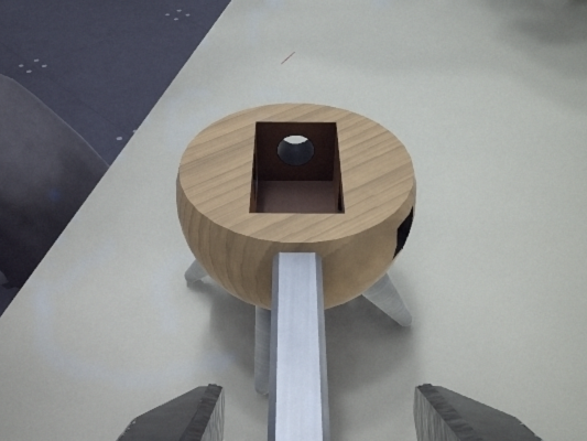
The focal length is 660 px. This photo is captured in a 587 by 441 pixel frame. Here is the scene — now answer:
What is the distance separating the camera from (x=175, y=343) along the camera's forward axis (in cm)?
15.8

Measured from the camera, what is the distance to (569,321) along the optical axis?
0.538ft

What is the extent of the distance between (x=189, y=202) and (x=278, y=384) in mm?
45

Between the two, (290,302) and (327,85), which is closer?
(290,302)

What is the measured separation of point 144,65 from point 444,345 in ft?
5.98

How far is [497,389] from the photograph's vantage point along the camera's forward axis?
149 millimetres

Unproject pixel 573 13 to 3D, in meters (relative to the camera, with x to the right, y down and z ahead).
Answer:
(0.128, -0.094, 0.303)

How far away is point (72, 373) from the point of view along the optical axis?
0.15 metres

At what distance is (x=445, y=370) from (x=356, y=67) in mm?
146

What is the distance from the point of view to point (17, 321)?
162 millimetres

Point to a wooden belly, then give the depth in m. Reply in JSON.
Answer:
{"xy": [328, 245], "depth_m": 0.122}

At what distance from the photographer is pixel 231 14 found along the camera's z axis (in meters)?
0.30

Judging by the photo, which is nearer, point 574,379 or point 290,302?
point 290,302

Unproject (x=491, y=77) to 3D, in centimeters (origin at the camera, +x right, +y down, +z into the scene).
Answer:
(7.7, -5.5, 25.7)

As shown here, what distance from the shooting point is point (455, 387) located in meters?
0.15

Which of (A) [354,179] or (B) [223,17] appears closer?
(A) [354,179]

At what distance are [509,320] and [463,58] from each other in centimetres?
13.9

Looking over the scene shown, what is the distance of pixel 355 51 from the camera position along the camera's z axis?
273 mm
